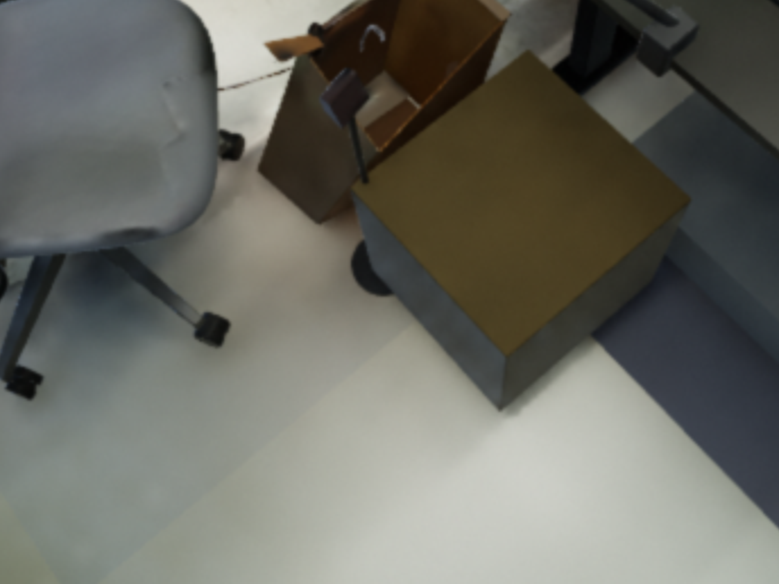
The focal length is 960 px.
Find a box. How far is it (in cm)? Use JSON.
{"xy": [535, 259], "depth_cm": 154.9}
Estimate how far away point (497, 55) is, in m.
2.164
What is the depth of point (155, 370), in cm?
194.4
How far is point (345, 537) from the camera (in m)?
1.795
